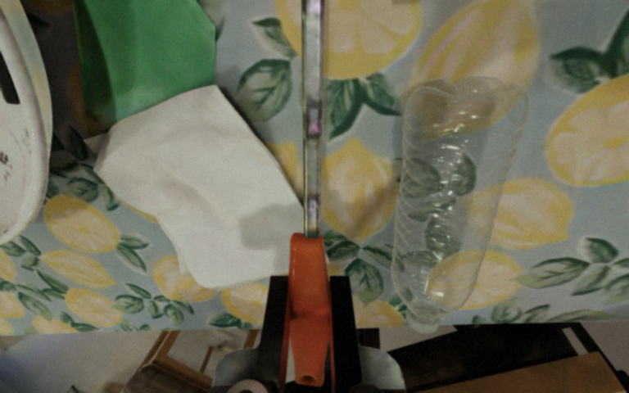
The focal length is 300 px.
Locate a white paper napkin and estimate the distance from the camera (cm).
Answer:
[214,194], 24.2 cm

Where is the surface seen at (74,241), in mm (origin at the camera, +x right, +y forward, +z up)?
(-261, 325, -49)

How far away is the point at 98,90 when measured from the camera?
222 mm

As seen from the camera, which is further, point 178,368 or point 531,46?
point 178,368

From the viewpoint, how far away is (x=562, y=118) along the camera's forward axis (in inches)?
7.41

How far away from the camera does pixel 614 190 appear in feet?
0.682

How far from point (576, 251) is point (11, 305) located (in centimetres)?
67.2

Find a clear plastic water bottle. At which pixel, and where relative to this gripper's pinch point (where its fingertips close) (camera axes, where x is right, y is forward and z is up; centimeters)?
(454,236), offset (8.4, 5.9, 1.5)

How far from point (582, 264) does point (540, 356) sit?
99mm

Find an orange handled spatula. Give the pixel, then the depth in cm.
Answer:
(316,313), 11.4 cm

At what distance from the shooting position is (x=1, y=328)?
0.467m

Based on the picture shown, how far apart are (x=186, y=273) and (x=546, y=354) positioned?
1.152 ft

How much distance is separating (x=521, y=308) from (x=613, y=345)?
1.663m

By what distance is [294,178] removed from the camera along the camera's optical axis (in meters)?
0.241

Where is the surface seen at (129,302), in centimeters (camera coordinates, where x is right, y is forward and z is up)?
(-23.0, 37.3, -13.2)

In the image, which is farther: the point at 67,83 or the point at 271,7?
the point at 67,83

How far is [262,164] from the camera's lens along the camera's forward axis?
0.762ft

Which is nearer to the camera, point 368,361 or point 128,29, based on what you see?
point 368,361

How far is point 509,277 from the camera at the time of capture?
0.861ft

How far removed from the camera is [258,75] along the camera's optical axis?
0.661 ft
